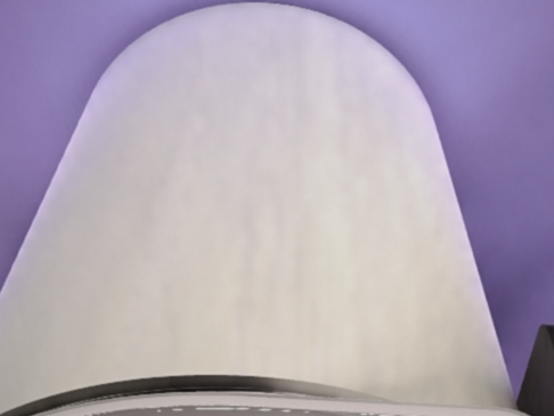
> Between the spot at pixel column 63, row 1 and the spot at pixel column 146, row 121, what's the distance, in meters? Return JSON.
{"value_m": 0.051}
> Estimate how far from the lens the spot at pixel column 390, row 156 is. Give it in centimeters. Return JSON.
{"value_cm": 11.2}
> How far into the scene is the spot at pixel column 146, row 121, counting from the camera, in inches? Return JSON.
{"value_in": 4.5}
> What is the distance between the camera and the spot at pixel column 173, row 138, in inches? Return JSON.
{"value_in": 4.2}
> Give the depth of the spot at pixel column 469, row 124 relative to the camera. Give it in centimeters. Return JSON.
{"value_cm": 16.4}
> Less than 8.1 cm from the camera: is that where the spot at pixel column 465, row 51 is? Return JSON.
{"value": false}
